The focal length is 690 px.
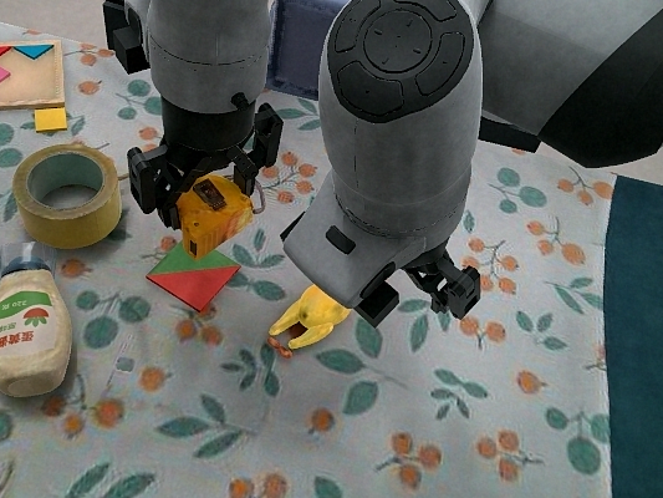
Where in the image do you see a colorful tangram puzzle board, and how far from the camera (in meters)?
(25,76), 0.850 meters

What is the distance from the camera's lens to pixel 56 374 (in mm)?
603

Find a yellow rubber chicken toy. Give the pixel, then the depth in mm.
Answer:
[309,306], 685 mm

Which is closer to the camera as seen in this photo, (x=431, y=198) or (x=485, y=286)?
(x=431, y=198)

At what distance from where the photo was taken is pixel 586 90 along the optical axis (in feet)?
1.166

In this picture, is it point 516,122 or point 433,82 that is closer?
point 433,82

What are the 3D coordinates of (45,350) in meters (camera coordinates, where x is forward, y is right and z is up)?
(0.605, -0.254, -0.090)

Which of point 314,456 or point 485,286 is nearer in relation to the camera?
point 314,456

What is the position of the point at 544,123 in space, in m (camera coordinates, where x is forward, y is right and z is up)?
(0.385, 0.117, 0.069)

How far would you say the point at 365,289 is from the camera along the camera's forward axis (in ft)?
1.454

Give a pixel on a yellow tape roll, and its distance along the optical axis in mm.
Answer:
[103,212], 703 mm

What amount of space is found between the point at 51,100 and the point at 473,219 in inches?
20.83

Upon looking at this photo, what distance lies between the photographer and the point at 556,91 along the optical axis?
0.365 metres

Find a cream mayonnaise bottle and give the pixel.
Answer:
(41, 338)

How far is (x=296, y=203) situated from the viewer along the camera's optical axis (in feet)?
2.630

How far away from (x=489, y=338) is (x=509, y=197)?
8.21 inches

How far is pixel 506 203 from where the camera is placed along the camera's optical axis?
33.62 inches

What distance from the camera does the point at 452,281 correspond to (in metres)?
0.532

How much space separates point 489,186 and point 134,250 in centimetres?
43.6

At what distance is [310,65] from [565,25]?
77.5 cm

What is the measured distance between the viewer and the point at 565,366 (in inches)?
28.69
